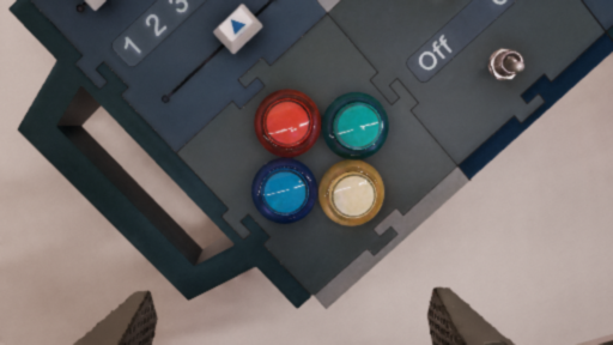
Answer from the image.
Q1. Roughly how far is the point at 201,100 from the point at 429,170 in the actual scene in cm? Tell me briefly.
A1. Looks like 11.9 cm.

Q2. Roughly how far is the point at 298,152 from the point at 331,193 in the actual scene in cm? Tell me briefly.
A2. Looks like 2.5 cm.

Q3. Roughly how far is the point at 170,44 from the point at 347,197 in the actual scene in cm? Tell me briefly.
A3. Looks like 11.2 cm.

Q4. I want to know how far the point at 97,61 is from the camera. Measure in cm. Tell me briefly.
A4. Roughly 21.4 cm.

